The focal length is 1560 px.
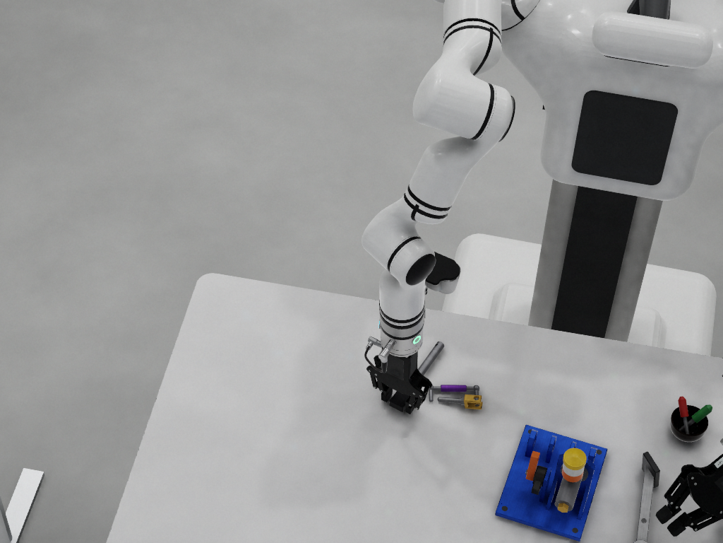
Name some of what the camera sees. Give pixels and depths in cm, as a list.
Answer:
- yellow white orange cylinder (573,466): 195.9 cm
- brake pedal (648,464): 207.6 cm

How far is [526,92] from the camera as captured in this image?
12.011 feet

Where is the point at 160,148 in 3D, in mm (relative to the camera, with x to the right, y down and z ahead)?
(-454, -278, 3519)

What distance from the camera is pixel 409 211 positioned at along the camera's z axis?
6.061ft

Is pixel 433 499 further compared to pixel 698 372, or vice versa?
pixel 698 372

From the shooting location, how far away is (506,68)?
12.182 feet

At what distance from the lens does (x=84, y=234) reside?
3.349 m

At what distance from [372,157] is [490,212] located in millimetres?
305

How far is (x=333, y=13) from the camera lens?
3827 mm

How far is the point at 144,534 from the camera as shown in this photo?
6.676 feet

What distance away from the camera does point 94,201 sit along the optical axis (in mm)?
3410

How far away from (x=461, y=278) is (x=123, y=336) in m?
0.730

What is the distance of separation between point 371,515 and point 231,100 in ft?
5.736

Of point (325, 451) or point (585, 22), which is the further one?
point (325, 451)

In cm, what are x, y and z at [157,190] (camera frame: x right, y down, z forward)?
(-45.1, -17.8, 343.5)

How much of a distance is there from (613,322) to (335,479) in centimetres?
69.7

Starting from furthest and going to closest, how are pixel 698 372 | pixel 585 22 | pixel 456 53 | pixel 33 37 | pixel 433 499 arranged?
1. pixel 33 37
2. pixel 698 372
3. pixel 433 499
4. pixel 585 22
5. pixel 456 53

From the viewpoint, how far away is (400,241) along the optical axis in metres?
1.877
